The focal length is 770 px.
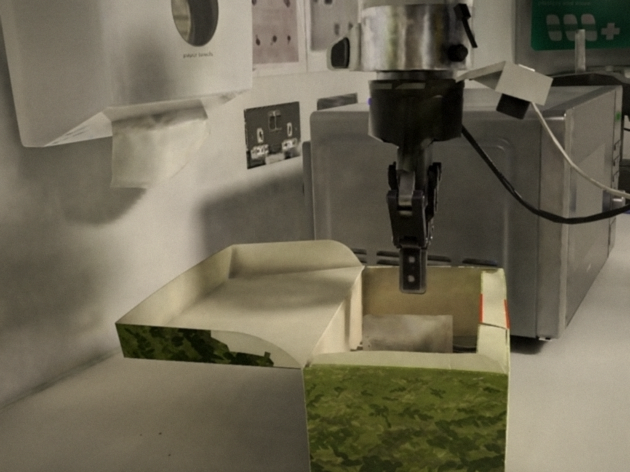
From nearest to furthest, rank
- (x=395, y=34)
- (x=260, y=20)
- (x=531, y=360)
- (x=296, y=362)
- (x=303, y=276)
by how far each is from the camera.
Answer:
(x=296, y=362)
(x=395, y=34)
(x=303, y=276)
(x=531, y=360)
(x=260, y=20)

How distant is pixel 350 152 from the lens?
33.73 inches

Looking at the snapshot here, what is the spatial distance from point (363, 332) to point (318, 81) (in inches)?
25.81

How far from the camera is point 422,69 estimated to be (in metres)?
0.56

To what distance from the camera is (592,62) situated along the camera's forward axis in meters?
2.13

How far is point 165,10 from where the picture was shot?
2.323 feet

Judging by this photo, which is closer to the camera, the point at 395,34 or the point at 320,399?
the point at 320,399

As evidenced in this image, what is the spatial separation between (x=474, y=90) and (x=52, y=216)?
0.64 metres

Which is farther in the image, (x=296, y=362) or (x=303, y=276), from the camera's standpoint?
(x=303, y=276)

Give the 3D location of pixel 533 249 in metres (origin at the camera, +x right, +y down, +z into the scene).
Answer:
(0.224, 0.014, 0.789)

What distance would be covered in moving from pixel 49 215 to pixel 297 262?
256mm

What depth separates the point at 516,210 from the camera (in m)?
0.79

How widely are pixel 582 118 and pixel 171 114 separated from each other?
44.1 centimetres

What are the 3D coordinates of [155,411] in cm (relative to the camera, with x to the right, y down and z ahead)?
(-15.0, 16.5, 72.4)

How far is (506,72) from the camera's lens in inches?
20.99

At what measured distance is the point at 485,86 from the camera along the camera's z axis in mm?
1970

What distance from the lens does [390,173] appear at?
23.76 inches
